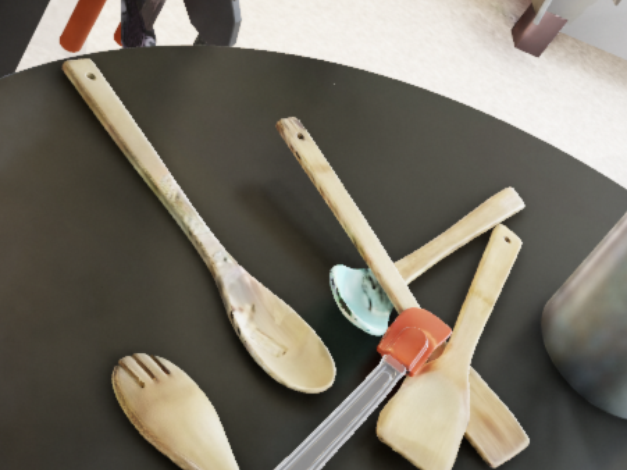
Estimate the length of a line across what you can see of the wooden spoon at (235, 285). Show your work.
Actual size ≈ 25.8 cm
Opposite edges: (94, 114), (322, 391)
Size in pixels = √((322 − 94)² + (391 − 114)²) = 359 px
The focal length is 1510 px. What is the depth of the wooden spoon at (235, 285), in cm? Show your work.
Depth = focal length × actual size ÷ size in pixels = 1510 × 25.8 ÷ 359 = 108.5 cm
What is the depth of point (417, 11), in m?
2.904
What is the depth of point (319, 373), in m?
1.001
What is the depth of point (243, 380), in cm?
97.3
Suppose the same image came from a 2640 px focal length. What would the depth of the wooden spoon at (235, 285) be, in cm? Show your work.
Depth = focal length × actual size ÷ size in pixels = 2640 × 25.8 ÷ 359 = 189.7 cm
